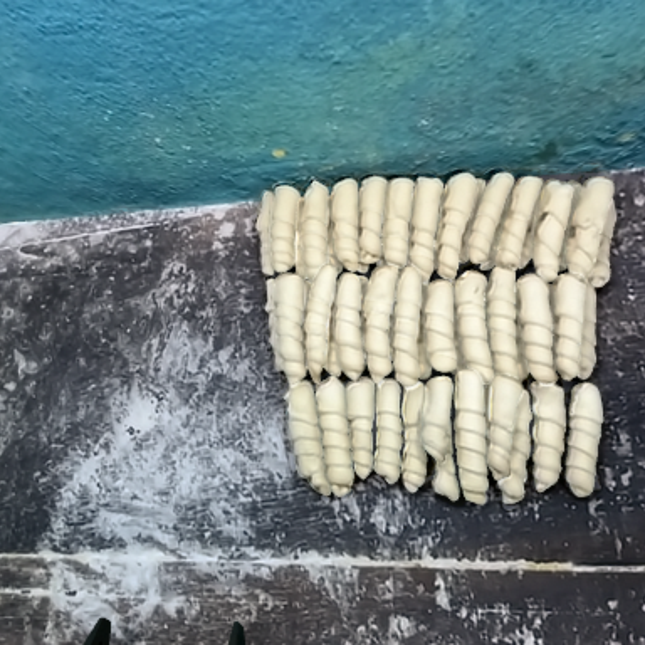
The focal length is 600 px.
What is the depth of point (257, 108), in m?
0.456
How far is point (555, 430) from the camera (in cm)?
46.9
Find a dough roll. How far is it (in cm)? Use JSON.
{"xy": [439, 422], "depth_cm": 47.1}
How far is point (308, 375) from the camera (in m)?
0.536
